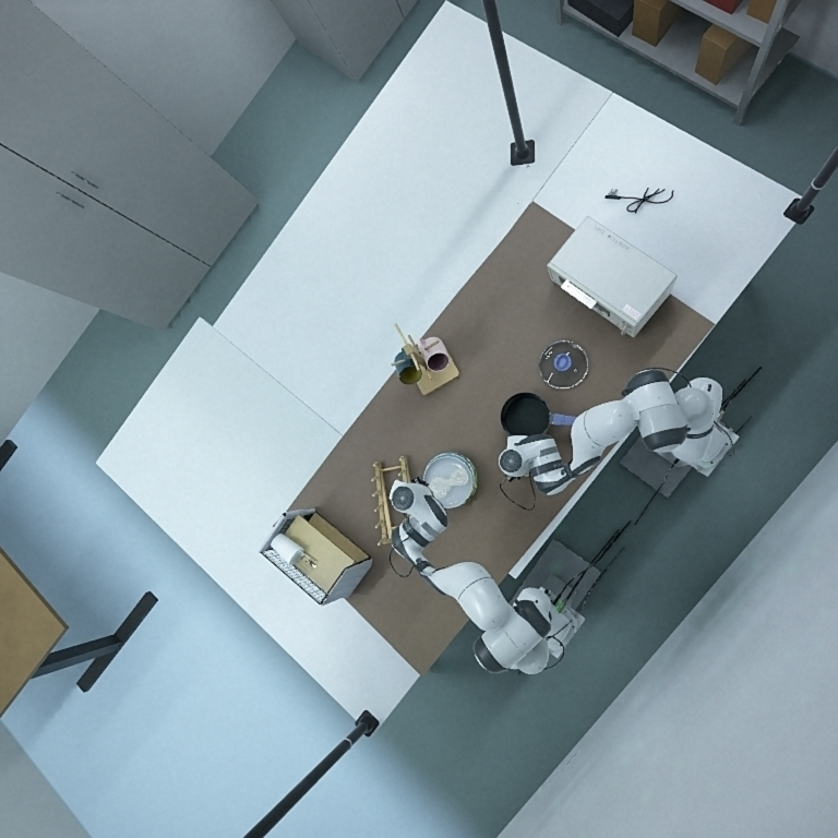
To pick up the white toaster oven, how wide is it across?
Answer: Approximately 0.8 ft.
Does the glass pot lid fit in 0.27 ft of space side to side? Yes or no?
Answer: No.
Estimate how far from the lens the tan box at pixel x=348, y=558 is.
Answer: Approximately 7.5 ft.
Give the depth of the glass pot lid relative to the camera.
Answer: Approximately 7.5 ft.
